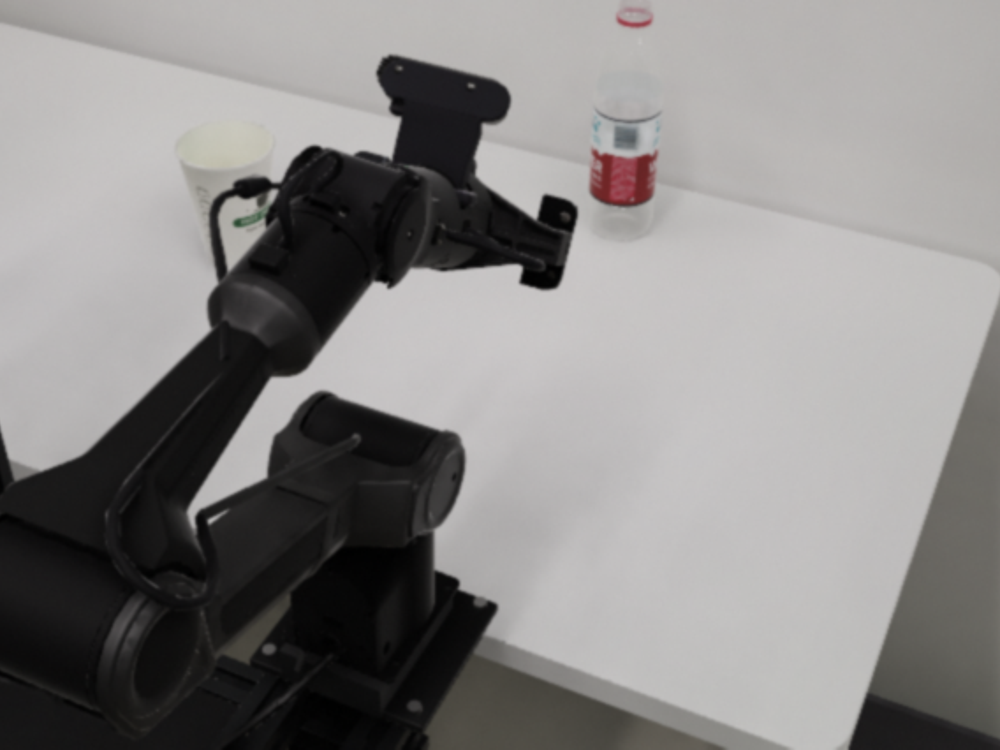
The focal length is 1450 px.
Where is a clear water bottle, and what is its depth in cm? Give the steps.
Location: (611, 183)
Endpoints: (593, 115), (661, 119)
Span in pixels = √((661 - 593)² + (119 - 115)²) = 68 px
Physical span ≈ 6.0 cm
Depth = focal length · physical span / span in pixels = 1450 · 6.0 / 68 = 127.9 cm
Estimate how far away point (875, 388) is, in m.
1.187
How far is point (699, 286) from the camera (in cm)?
129.8
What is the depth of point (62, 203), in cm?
139.9
